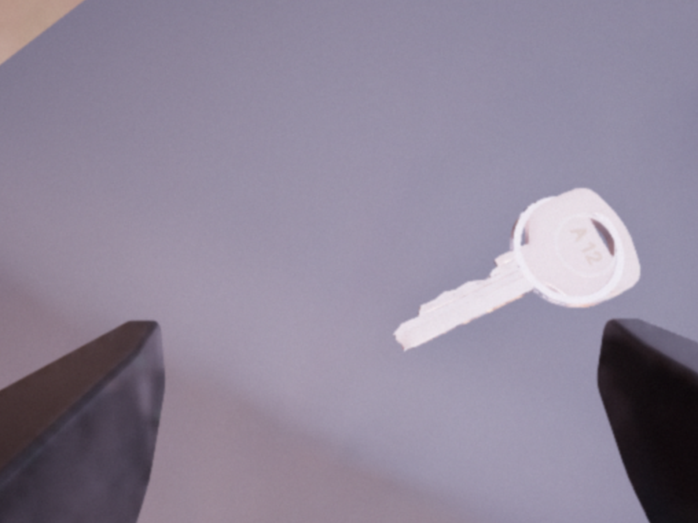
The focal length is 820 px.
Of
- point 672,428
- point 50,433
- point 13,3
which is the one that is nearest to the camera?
point 50,433

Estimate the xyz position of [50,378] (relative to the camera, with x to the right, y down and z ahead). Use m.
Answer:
(-0.031, 0.012, 0.085)

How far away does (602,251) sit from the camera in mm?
185

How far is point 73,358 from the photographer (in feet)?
0.299

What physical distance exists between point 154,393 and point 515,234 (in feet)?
0.335

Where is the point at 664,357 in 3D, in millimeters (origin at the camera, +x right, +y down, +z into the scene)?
(36, 11, 94)

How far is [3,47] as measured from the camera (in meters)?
0.177

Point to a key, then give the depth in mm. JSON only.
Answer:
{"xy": [558, 268], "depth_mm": 181}

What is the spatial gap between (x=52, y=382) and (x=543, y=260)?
4.83 inches

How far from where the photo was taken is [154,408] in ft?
0.341

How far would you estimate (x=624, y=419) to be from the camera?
4.11 inches

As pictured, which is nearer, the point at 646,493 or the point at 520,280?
the point at 646,493

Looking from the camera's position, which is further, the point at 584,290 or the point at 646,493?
the point at 584,290

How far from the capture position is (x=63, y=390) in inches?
3.21

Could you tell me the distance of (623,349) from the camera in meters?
0.105

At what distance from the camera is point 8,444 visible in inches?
2.72
